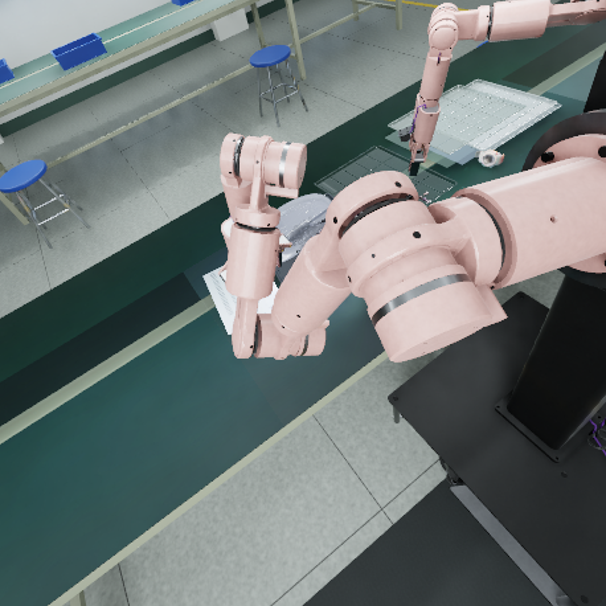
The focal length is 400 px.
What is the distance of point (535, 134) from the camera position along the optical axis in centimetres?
109.2

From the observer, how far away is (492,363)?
118.9 centimetres

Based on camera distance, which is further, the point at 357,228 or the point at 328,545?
the point at 328,545

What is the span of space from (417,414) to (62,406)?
34.73 inches

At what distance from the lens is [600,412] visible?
1.067 m

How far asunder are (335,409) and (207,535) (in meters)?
0.594

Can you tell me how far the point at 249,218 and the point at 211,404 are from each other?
44.4 centimetres

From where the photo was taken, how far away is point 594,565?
90.5cm

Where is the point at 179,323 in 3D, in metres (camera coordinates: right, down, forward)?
(-0.293, 0.045, 0.934)

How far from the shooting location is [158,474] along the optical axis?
2.414 feet

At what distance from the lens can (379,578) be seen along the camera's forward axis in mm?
1230

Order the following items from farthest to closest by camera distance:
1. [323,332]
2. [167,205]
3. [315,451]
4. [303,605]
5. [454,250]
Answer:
[167,205], [315,451], [303,605], [323,332], [454,250]

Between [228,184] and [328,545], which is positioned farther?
[328,545]

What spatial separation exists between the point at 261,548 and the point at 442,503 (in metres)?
0.582

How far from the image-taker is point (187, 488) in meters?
0.712

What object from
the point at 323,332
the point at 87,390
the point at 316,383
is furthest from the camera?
the point at 87,390

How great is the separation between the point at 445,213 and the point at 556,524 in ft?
3.100

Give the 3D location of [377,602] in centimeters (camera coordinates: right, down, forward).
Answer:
(20.4, 82.4, 120.0)

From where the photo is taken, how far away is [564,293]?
0.688m

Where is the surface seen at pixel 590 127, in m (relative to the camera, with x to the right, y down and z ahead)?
(0.255, -0.157, 0.352)

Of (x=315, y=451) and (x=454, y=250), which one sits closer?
(x=454, y=250)

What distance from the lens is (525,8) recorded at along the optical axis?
709 millimetres

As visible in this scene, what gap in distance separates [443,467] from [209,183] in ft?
7.035
